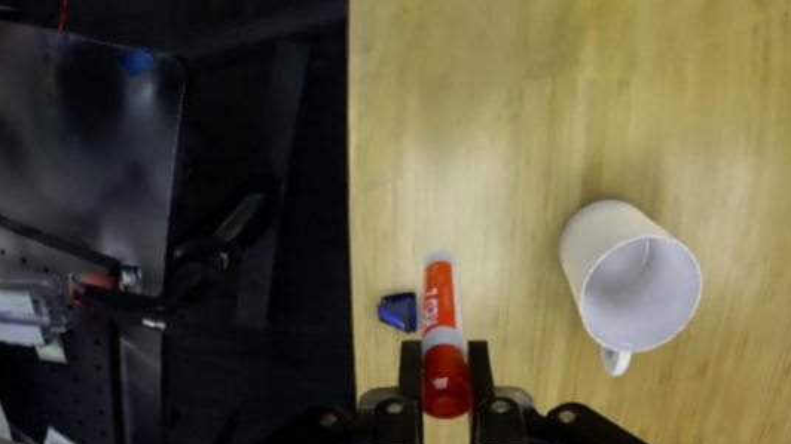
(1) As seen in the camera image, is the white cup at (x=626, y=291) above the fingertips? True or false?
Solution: True.
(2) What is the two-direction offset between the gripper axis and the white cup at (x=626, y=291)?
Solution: Right: 125 millimetres, down: 51 millimetres.
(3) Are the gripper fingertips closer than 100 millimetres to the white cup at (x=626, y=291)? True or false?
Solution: False.
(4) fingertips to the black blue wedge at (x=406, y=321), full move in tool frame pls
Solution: Left: 24 millimetres, down: 74 millimetres, forward: 172 millimetres.
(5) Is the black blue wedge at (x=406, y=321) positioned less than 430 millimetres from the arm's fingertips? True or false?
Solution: True.
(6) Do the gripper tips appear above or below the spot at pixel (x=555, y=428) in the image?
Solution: Above.
